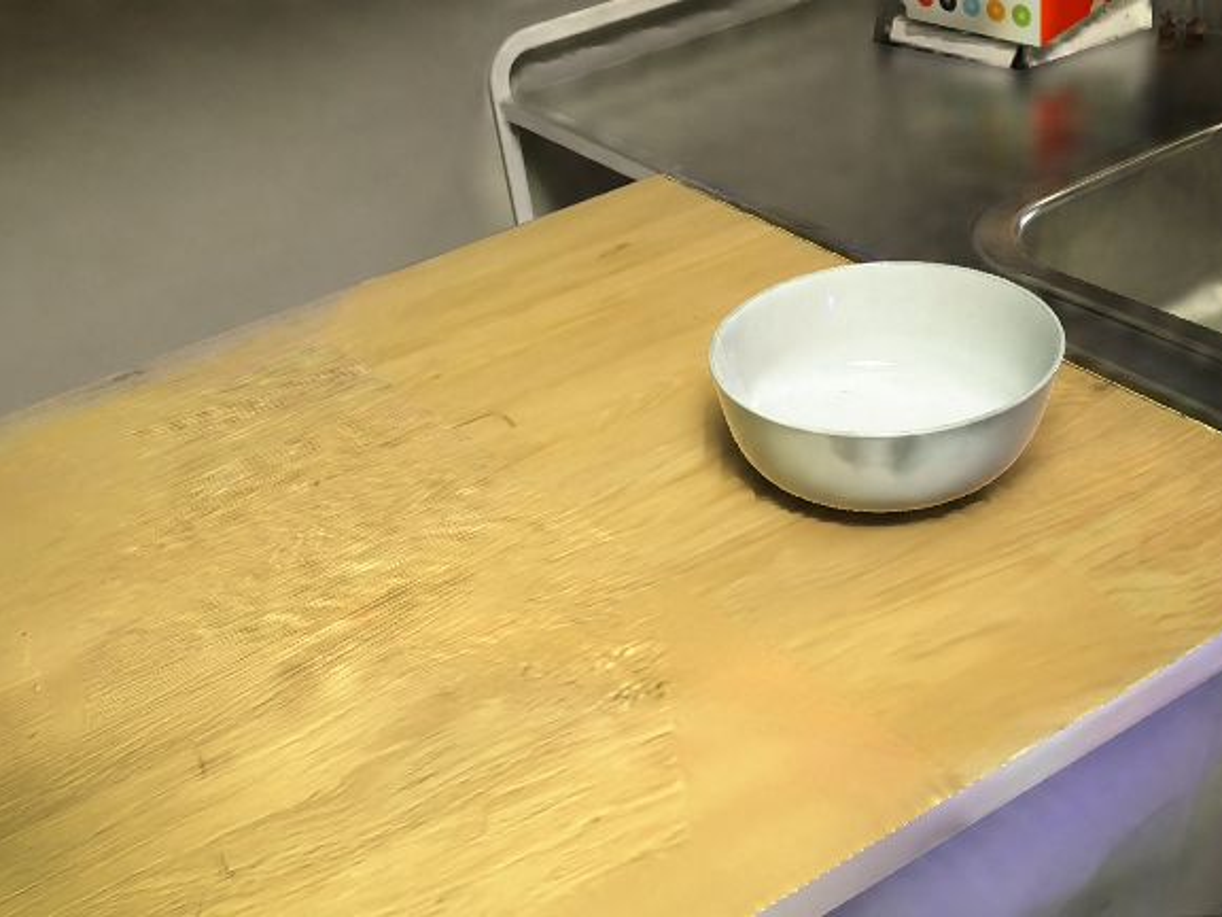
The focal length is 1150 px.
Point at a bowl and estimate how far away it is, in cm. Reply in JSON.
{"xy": [813, 414], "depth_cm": 65.8}
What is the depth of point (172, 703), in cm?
56.7
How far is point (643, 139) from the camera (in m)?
1.124
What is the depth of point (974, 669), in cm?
49.5
